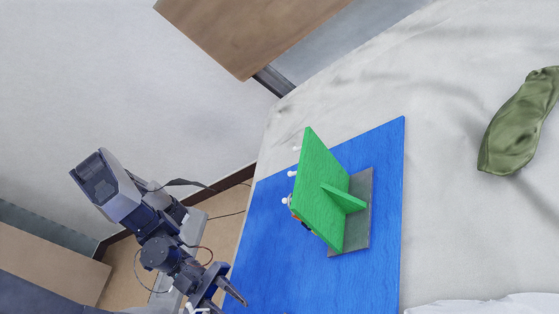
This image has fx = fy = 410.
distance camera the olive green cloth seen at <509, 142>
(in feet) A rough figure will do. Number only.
2
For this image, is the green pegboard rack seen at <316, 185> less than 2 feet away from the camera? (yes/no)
no
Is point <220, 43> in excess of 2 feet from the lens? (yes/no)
yes
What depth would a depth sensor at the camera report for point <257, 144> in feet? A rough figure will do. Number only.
7
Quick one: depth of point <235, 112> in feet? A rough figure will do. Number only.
6
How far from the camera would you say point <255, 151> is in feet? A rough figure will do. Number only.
7
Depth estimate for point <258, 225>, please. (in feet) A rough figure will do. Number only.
4
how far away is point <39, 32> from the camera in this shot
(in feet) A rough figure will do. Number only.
5
